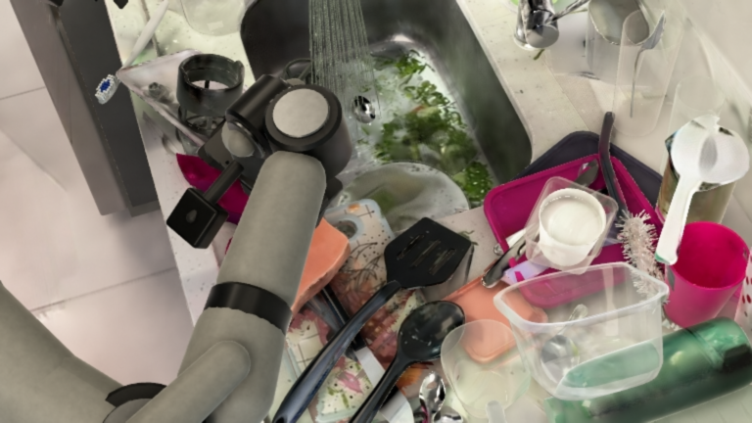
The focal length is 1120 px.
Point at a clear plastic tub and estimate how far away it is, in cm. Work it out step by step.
Position in the image: (625, 325)
Endpoints: (521, 348), (660, 313)
Size in pixels = √((660 - 521)² + (348 - 313)²) = 143 px
True size ≈ 13.6 cm
Distance = focal length · true size / size in pixels = 1120 · 13.6 / 143 = 106.5 cm
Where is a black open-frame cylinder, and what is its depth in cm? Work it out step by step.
Position in the image: (219, 66)
Endpoints: (203, 135), (213, 54)
Size in pixels = √((213 - 203)² + (135 - 54)²) = 82 px
True size ≈ 9.9 cm
Distance = focal length · true size / size in pixels = 1120 · 9.9 / 82 = 135.2 cm
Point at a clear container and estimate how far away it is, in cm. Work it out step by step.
Position in the image: (634, 91)
Endpoints: (616, 68), (670, 75)
Size in pixels = √((670 - 616)² + (75 - 68)²) = 54 px
True size ≈ 6.1 cm
Distance = focal length · true size / size in pixels = 1120 · 6.1 / 54 = 126.5 cm
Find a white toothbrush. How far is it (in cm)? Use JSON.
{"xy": [157, 21], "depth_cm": 144.2}
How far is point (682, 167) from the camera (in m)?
1.16
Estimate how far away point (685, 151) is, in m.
1.17
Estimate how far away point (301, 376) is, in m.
1.15
